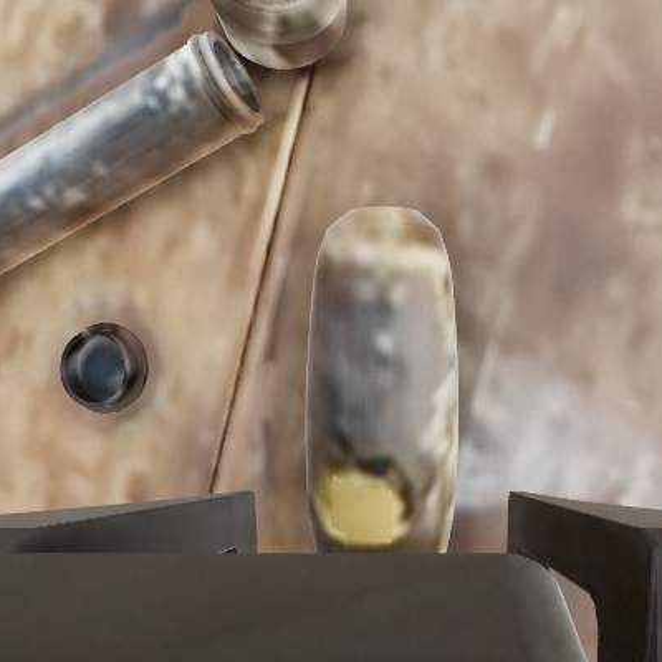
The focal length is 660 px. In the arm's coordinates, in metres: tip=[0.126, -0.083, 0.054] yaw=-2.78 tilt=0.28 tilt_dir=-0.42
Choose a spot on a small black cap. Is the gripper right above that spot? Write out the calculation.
Small black cap: at (98, 381)
Spot straight below the gripper: (406, 496)
Error right in the picture ≈ -0.086 m
Error up in the picture ≈ 0.027 m
Picture right, in the arm's axes = (cos(yaw), sin(yaw)) = (cos(-2.78), sin(-2.78)) = (-0.935, -0.354)
Picture up, in the arm's axes = (-sin(yaw), cos(yaw)) = (0.354, -0.935)
Move = error right × picture right + error up × picture up = -0.086 × (-0.935, -0.354) + 0.027 × (0.354, -0.935) = (0.090, 0.005) m
Target = tip + move = (0.126, -0.083) + (0.090, 0.005) = (0.216, -0.078) m
Distance to move = √(0.090² + 0.005²) = 0.090 m
Lined up (within 0.02 m)? 0.090 ≥ 0.02, so no
